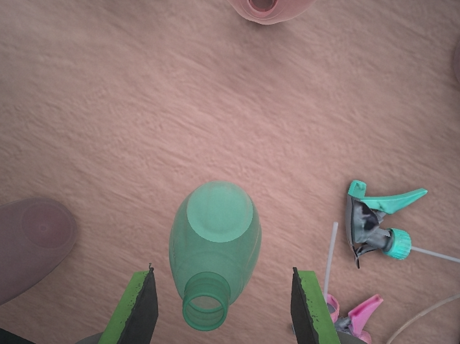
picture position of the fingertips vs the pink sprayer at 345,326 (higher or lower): higher
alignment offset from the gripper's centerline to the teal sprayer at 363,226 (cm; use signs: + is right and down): 13.8, 5.8
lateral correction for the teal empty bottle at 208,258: left
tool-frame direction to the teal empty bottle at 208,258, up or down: down
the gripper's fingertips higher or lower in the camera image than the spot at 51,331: higher
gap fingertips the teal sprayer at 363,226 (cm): 20.3
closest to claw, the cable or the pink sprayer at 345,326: pink sprayer
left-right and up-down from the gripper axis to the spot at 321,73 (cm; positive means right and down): 9.0, -9.4
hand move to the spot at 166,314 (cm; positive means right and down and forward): -8.0, 18.6, 14.6
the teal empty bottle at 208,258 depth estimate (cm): 15.8
